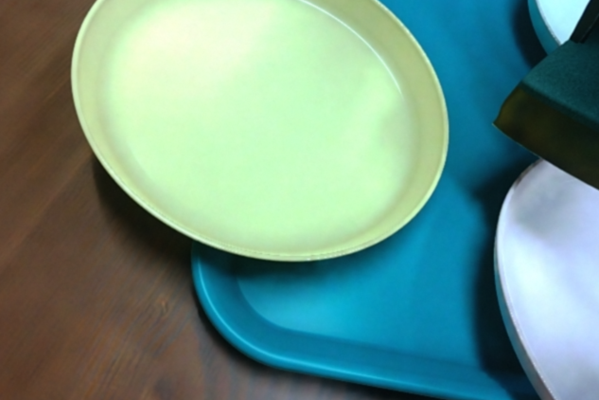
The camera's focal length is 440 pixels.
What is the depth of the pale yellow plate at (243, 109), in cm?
21.8
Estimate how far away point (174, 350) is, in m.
0.189
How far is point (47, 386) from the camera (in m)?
0.179
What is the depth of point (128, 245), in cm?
21.0
